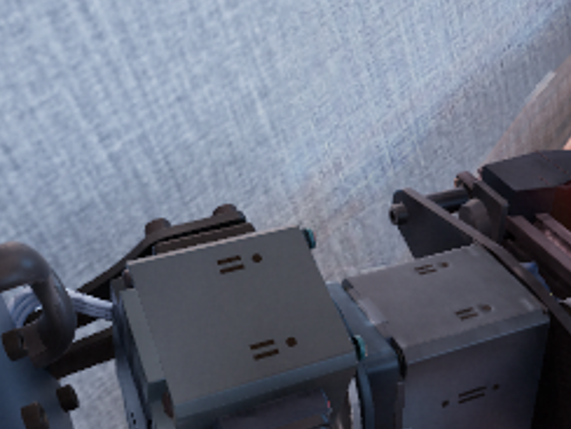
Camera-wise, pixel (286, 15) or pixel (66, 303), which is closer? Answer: pixel (66, 303)
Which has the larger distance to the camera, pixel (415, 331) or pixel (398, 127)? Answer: pixel (398, 127)
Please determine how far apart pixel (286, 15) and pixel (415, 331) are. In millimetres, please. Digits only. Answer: 195
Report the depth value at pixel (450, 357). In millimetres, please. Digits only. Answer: 162
